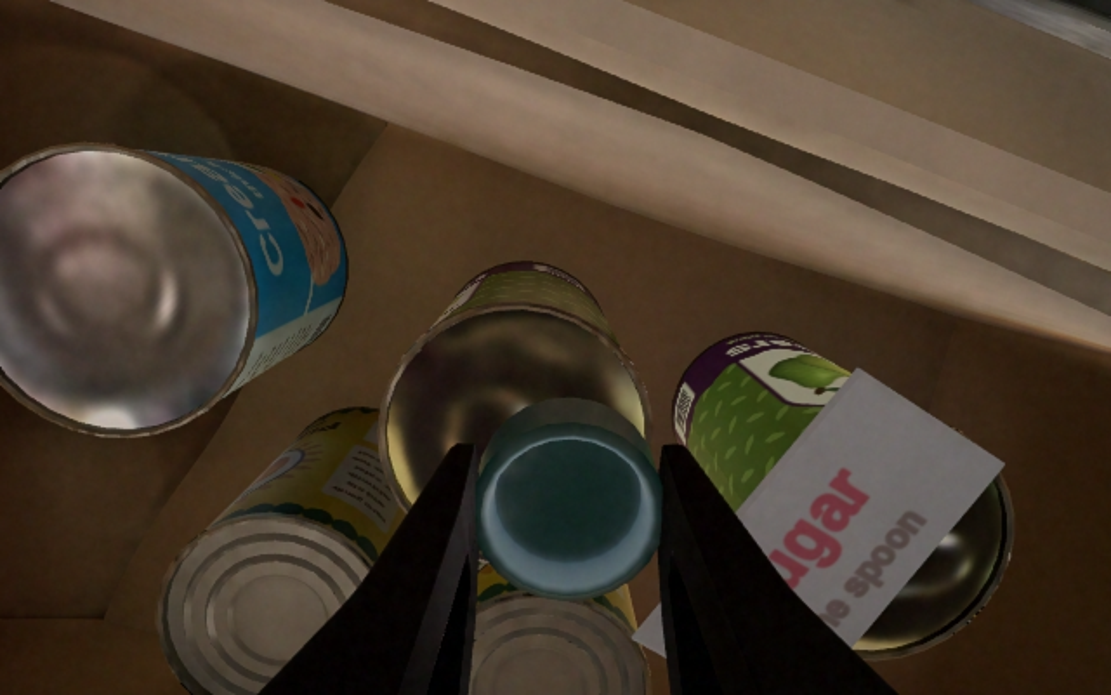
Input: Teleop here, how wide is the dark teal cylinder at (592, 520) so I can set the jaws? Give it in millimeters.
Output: 26
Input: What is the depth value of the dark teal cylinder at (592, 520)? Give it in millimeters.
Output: 112
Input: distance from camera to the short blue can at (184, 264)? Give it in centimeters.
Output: 16.1
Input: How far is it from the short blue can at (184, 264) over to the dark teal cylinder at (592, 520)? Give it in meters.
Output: 0.110
